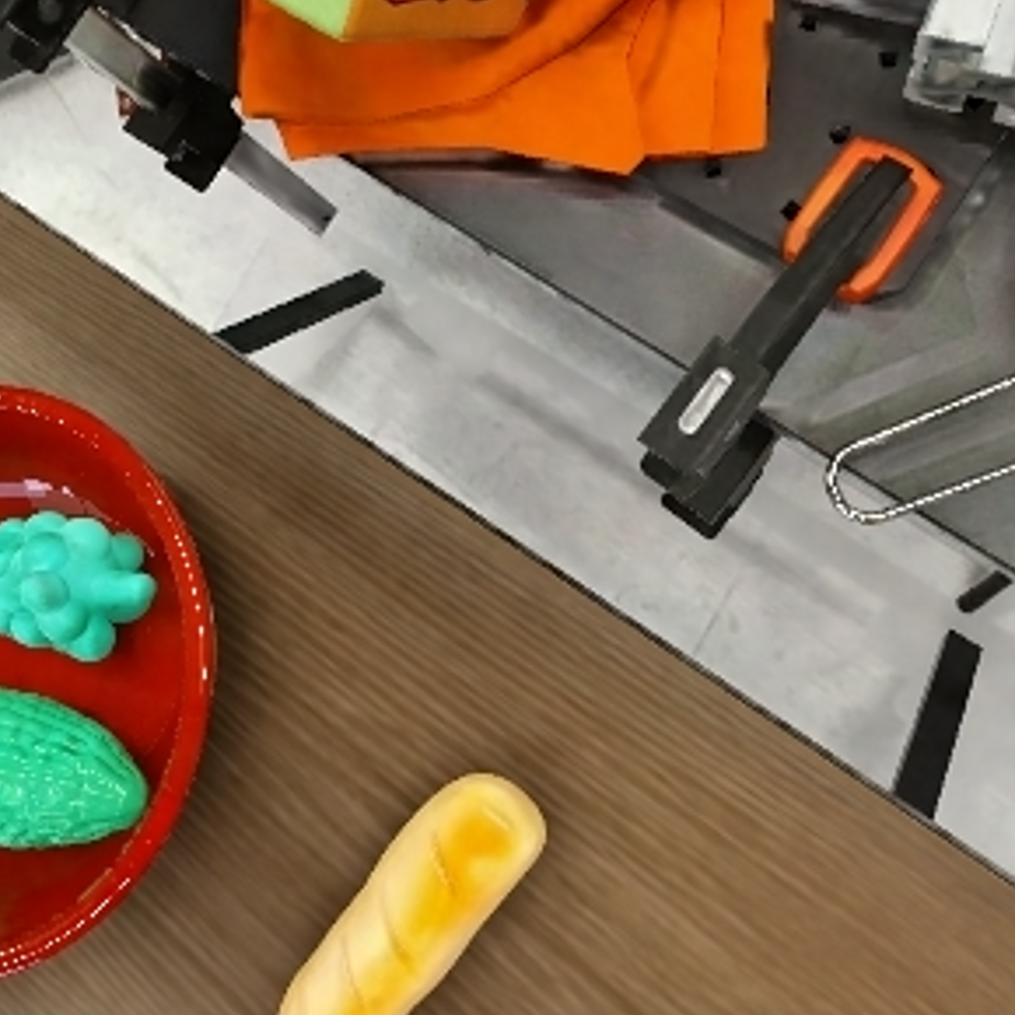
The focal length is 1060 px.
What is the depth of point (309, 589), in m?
0.327
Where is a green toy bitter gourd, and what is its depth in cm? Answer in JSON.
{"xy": [57, 775], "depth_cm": 29.4}
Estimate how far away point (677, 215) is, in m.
0.314
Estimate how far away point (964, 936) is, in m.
0.267
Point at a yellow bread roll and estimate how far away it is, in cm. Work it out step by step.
Position in the image: (474, 873)
Endpoints: (353, 899), (446, 972)
Size in the image = √((446 - 353)² + (972 - 899)²) = 118 px
Actual size ≈ 3.1 cm
Distance = focal length · actual size / size in the image = 1060 · 3.1 / 118 = 27.8 cm
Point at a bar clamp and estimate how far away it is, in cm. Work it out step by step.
Position in the image: (684, 449)
Endpoints: (664, 506), (913, 158)
Size in the image = √((913 - 664)² + (506 - 158)²) = 428 px
Actual size ≈ 11.1 cm
Distance = focal length · actual size / size in the image = 1060 · 11.1 / 428 = 27.5 cm
